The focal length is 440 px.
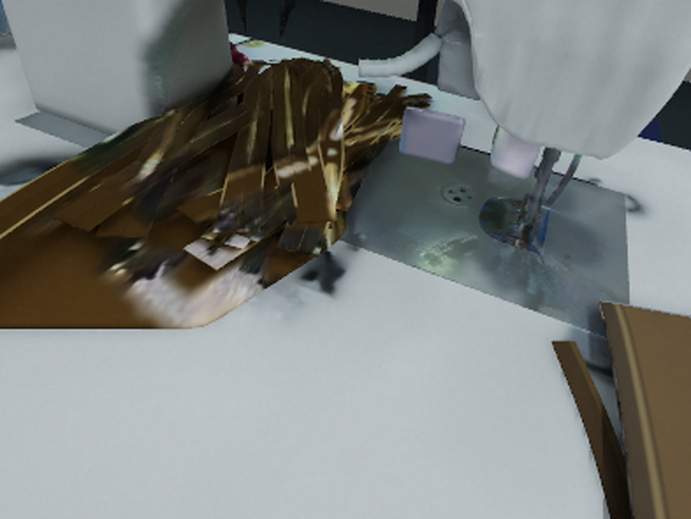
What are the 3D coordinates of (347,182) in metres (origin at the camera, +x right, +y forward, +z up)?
(0.006, 0.341, 0.064)

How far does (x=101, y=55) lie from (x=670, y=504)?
0.440 m

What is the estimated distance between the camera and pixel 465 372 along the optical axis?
23.8 cm

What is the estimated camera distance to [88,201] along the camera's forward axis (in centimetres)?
28.7

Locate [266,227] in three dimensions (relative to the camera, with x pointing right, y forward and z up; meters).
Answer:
(-0.046, 0.291, 0.024)

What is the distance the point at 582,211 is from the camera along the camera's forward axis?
0.338 m

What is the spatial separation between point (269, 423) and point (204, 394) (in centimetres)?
3.5

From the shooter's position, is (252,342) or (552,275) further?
(552,275)

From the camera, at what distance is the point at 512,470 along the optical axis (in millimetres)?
205

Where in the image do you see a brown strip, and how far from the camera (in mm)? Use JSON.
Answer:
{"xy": [283, 101], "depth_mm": 403}

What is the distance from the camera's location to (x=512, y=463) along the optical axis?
20.7 cm

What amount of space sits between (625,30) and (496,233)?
0.163 m

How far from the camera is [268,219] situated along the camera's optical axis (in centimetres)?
29.9

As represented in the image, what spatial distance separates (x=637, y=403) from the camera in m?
0.213

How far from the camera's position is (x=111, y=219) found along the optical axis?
28.3cm

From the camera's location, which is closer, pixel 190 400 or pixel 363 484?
pixel 363 484

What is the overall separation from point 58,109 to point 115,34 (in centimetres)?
12.1

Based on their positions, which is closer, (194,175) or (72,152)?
(194,175)
